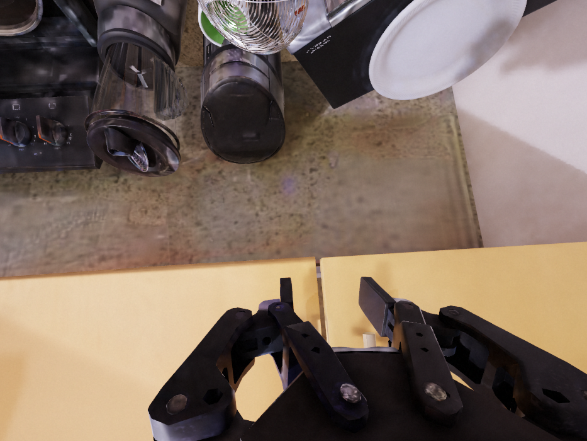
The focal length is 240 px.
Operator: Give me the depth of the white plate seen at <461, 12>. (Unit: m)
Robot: 0.425 meters.
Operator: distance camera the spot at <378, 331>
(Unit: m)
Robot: 0.133 meters.
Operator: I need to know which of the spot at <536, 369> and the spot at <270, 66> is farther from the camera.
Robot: The spot at <270, 66>.
